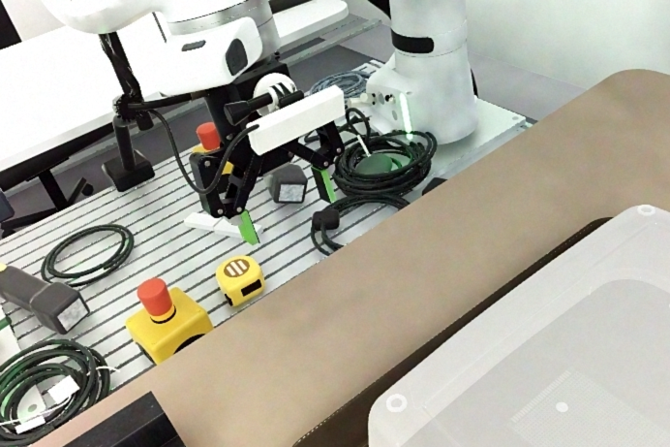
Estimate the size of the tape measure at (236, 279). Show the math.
True size ≈ 5.8 cm
Opposite edges: (220, 288), (260, 268)
Apparent size = √((260 − 220)² + (288 − 268)²) = 45 px
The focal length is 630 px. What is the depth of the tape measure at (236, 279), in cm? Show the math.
Distance from the camera = focal length × true size / apparent size = 630 × 5.8 / 45 = 81.2 cm
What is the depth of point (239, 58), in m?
0.499
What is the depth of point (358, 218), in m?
0.927
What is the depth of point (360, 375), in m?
0.542
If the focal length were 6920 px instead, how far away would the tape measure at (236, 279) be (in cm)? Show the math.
Distance from the camera = focal length × true size / apparent size = 6920 × 5.8 / 45 = 891.9 cm
